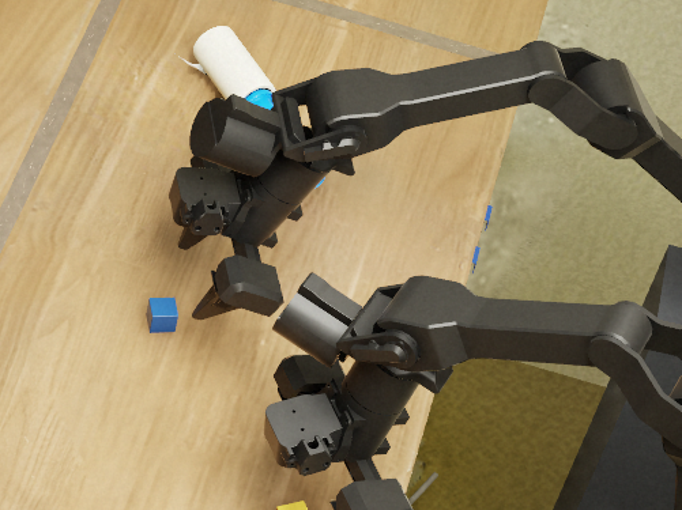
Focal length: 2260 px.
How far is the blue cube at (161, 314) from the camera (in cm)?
219.5
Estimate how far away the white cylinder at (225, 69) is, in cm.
245.2
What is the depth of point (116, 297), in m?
2.233
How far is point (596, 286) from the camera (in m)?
3.097
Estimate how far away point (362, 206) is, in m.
2.369
